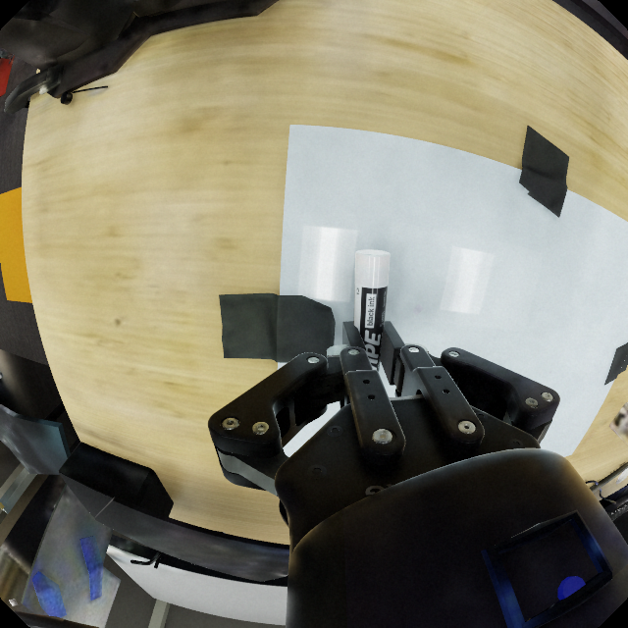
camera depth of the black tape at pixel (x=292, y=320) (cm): 18.7
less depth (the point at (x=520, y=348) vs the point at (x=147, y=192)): point at (x=147, y=192)
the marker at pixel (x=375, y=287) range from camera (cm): 14.6
